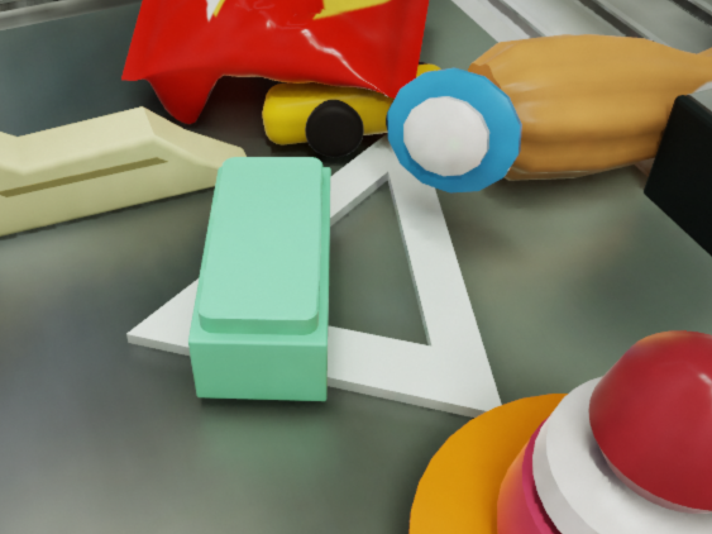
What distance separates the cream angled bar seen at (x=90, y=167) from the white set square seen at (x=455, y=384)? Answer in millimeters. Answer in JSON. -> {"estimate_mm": 105}
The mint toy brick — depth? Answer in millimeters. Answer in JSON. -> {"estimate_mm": 168}
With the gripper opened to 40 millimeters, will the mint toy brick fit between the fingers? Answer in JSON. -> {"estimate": true}
